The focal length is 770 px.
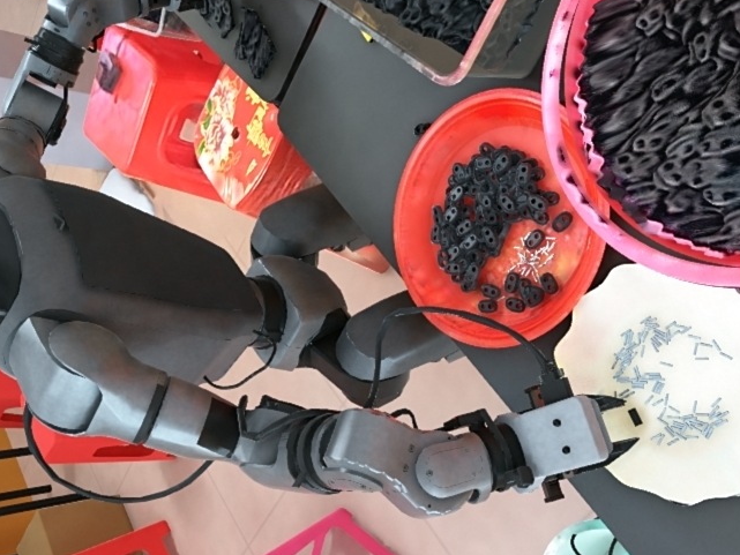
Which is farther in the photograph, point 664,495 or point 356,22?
point 356,22

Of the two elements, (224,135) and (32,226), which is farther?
(224,135)

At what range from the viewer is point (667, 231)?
1.850 feet

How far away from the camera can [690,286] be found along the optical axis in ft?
2.031

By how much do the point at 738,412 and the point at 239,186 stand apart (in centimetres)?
111.5

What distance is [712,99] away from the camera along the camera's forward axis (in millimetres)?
549

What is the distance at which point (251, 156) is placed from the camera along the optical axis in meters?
1.510

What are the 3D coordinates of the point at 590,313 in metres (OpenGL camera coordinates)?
(0.190, -0.031, -0.676)

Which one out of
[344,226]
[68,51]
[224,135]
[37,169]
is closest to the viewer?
[37,169]

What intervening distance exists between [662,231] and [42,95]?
74.9cm

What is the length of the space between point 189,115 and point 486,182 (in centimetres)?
123.8

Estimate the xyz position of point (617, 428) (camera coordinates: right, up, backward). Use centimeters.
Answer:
(21.1, -13.0, -66.6)

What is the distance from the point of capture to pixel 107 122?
1.912 metres

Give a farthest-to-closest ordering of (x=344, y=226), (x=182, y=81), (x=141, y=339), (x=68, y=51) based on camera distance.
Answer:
(x=182, y=81)
(x=344, y=226)
(x=68, y=51)
(x=141, y=339)

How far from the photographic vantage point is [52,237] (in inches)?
27.62

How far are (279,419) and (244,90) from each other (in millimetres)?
1029

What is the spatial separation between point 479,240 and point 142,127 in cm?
125.7

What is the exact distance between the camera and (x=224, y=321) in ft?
2.650

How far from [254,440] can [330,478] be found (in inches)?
3.71

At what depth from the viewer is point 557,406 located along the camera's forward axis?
554 mm

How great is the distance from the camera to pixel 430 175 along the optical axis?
81.3 centimetres

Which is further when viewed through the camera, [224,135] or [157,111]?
[157,111]

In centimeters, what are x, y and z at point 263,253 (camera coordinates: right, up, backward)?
(-14.6, 3.3, -106.1)
